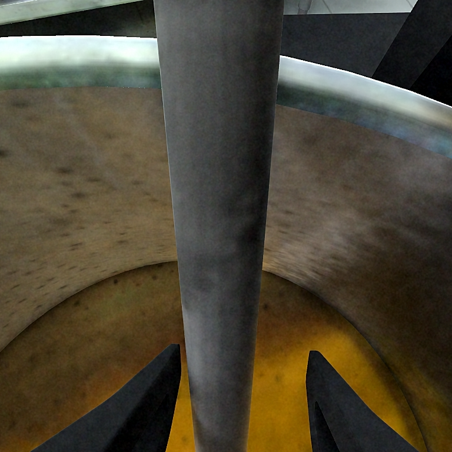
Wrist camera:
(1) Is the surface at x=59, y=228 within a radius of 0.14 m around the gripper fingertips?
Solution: Yes.
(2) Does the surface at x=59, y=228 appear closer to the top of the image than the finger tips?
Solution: Yes.
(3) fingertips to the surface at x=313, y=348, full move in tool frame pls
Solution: 0.050 m to the right, 0.099 m down, 0.111 m forward.
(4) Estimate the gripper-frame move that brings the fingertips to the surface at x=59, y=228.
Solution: 0.090 m to the left, 0.027 m up, 0.051 m forward.
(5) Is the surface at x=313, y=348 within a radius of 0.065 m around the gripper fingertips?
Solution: No.
